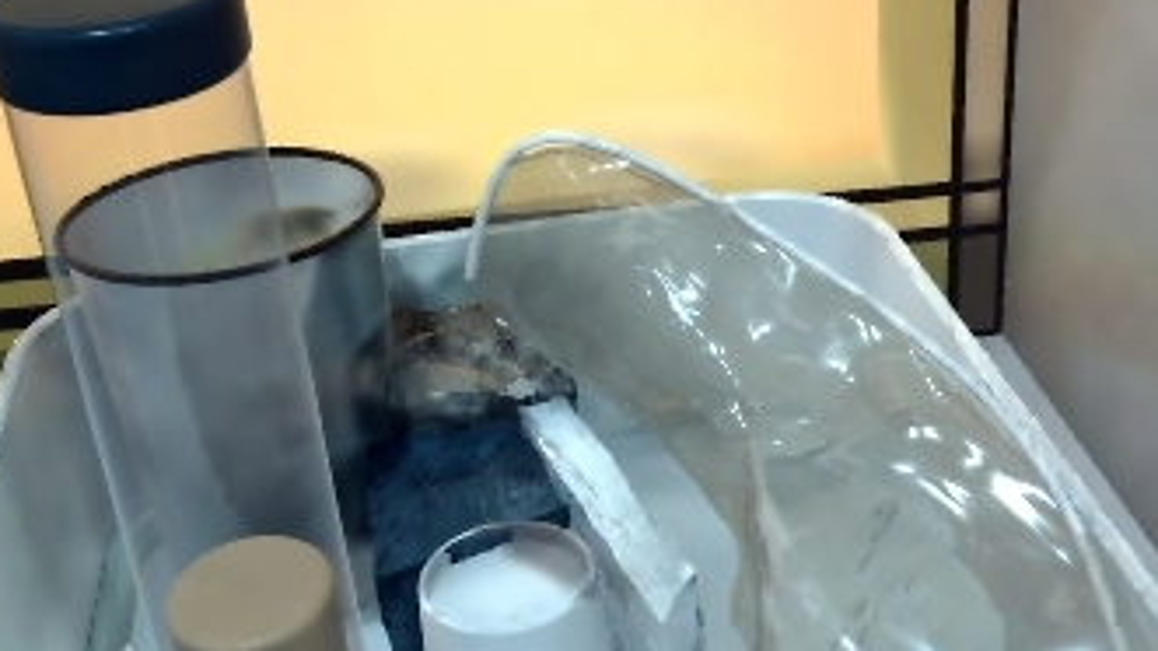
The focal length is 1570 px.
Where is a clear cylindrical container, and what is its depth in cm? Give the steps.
Position in the image: (183, 488)
Edges: (101, 465), (321, 421)
Apparent size = √((321 − 101)² + (465 − 421)²) = 224 px
Actual size ≈ 4.6 cm
Distance from the camera = focal length × actual size / apparent size = 1570 × 4.6 / 224 = 32.2 cm
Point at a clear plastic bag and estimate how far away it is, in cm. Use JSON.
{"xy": [904, 547], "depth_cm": 32.7}
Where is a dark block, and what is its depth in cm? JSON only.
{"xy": [460, 484], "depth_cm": 40.5}
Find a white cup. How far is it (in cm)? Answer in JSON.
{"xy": [484, 614], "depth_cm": 36.7}
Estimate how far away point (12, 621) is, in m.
0.376
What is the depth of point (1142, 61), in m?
0.442
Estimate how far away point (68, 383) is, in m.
0.452
